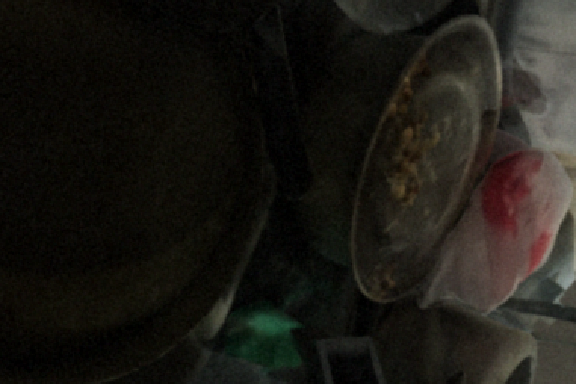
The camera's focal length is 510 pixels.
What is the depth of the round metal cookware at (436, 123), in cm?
36.7
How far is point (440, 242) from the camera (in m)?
0.49
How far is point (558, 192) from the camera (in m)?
0.50
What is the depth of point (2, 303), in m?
0.21
